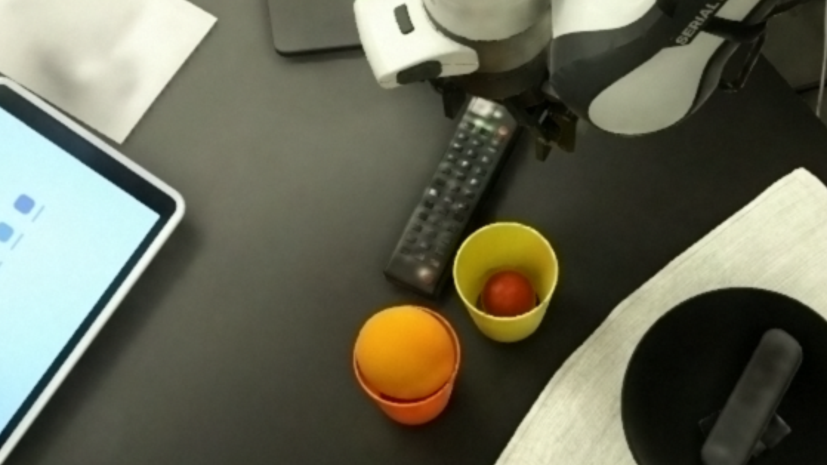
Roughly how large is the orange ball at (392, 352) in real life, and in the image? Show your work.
Physical size ~ 7.1 cm
Endpoints: (356, 352), (453, 352)
Size in pixels = 453 - 356 = 97 px
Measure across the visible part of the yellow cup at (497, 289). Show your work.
Physical size ~ 9.0 cm
Endpoints: (481, 331), (524, 225)
Size in pixels = sqrt((524 - 481)**2 + (331 - 225)**2) = 114 px
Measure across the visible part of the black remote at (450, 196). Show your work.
Physical size ~ 4.8 cm
Endpoints: (427, 184), (482, 213)
Size in pixels = sqrt((482 - 427)**2 + (213 - 184)**2) = 62 px
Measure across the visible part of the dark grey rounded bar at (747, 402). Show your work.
Physical size ~ 3.3 cm
Endpoints: (731, 393), (772, 416)
Size in pixels = sqrt((772 - 731)**2 + (416 - 393)**2) = 47 px
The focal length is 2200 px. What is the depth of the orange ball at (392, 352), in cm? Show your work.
Depth = focal length * physical size / size in pixels = 2200 * 7.1 / 97 = 161.0 cm
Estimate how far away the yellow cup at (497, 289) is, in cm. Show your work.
Depth = focal length * physical size / size in pixels = 2200 * 9.0 / 114 = 173.7 cm
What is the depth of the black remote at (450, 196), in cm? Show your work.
Depth = focal length * physical size / size in pixels = 2200 * 4.8 / 62 = 170.3 cm
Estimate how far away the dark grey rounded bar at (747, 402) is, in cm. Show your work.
Depth = focal length * physical size / size in pixels = 2200 * 3.3 / 47 = 154.5 cm
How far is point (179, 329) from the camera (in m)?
1.717
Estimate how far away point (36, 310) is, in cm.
168.6
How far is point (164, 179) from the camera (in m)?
1.770
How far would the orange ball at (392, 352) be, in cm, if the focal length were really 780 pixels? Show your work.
Depth = focal length * physical size / size in pixels = 780 * 7.1 / 97 = 57.1 cm
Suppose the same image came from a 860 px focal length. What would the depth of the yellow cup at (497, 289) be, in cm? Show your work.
Depth = focal length * physical size / size in pixels = 860 * 9.0 / 114 = 67.9 cm
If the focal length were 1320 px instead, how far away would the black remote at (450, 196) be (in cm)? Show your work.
Depth = focal length * physical size / size in pixels = 1320 * 4.8 / 62 = 102.2 cm
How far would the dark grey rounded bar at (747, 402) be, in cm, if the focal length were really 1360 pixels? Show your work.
Depth = focal length * physical size / size in pixels = 1360 * 3.3 / 47 = 95.5 cm
